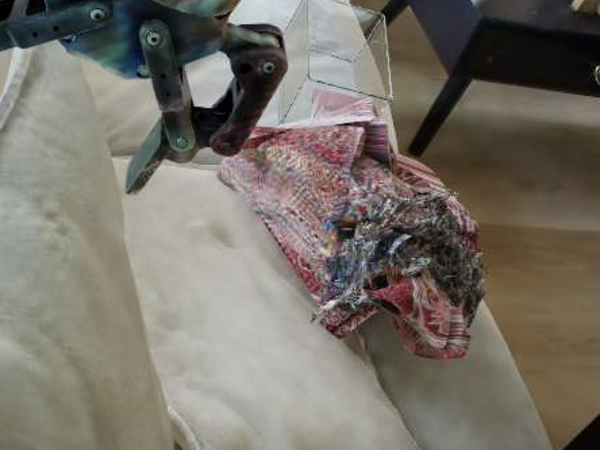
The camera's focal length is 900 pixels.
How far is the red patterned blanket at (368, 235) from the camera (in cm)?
102.7
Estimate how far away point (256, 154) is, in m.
1.097
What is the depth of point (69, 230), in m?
0.476
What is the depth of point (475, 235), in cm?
111.8
